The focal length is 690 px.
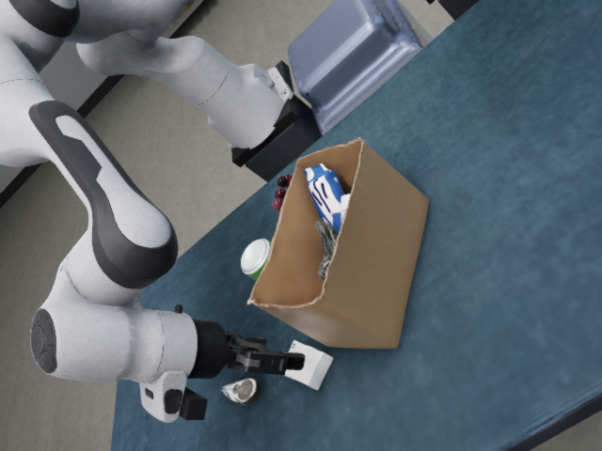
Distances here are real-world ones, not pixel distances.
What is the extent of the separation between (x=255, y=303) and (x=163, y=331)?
0.433 feet

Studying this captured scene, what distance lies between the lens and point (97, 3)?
1121mm

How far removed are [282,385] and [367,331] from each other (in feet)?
0.701

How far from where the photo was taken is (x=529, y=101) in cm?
95.6

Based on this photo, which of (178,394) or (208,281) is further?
(208,281)

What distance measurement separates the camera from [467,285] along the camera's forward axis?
86.9cm

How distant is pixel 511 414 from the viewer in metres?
0.739

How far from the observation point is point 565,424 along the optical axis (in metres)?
0.707

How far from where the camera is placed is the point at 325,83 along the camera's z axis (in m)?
1.385

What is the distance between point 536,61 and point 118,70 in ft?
2.458

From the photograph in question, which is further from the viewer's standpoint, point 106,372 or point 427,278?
point 427,278

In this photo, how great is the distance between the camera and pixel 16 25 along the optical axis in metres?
0.924

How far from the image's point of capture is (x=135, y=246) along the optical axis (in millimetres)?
753

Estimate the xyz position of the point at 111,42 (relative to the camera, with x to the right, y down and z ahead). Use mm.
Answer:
(-342, -330, 1252)

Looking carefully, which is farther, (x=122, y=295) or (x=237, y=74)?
(x=237, y=74)

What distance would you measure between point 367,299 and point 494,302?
15.4 centimetres

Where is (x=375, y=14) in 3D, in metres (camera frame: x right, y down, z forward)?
(0.144, -0.406, 1.336)

